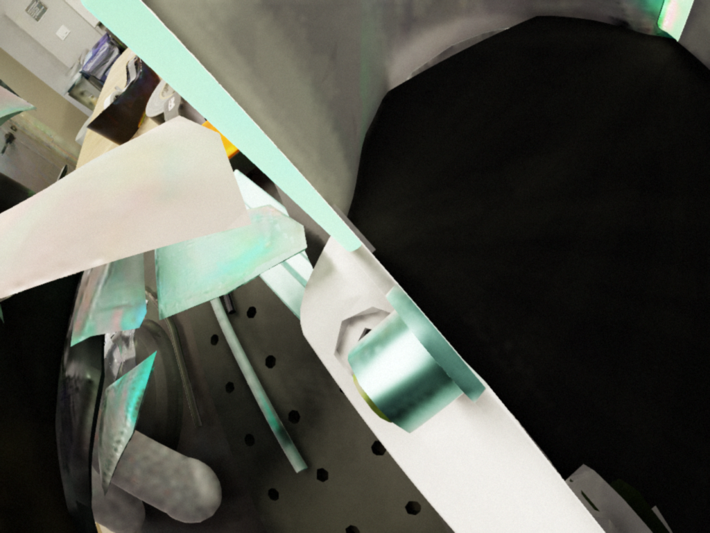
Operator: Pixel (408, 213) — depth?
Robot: Approx. 8.4 cm
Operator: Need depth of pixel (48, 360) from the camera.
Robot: Approx. 7.9 cm
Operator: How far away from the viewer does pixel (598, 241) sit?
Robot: Approx. 6.3 cm
